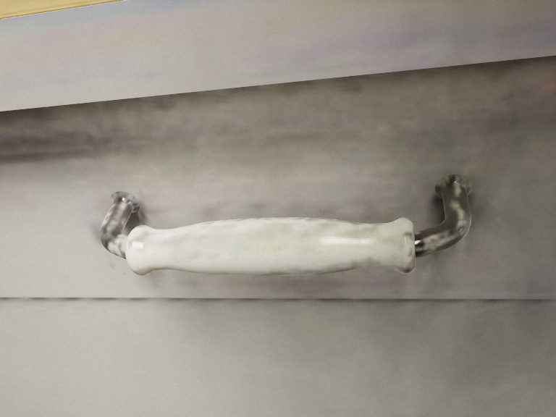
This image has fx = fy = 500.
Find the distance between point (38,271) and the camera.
About 25.5 centimetres.

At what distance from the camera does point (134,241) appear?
Approximately 17.7 centimetres.

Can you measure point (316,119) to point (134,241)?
Looks like 7.7 centimetres.

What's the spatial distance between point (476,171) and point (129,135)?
The distance is about 12.3 centimetres.

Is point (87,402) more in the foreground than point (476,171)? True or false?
False

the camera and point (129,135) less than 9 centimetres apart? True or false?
False

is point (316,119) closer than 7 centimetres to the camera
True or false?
False

